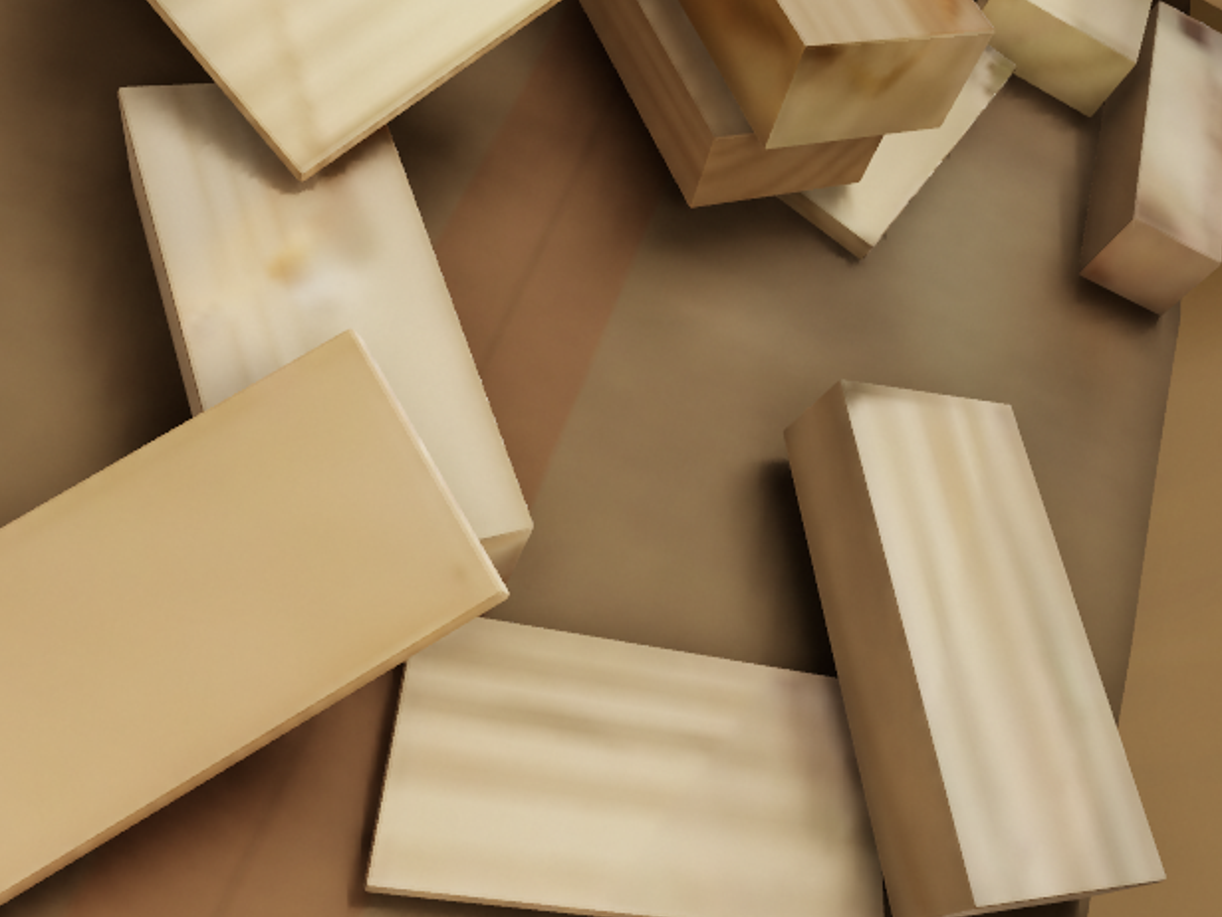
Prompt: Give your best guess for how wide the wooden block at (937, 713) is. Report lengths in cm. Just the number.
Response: 5.0

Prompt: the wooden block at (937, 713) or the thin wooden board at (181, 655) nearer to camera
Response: thin wooden board

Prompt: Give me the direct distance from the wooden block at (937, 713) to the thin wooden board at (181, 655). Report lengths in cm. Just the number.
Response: 11.8

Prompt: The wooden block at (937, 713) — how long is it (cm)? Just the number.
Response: 9.7

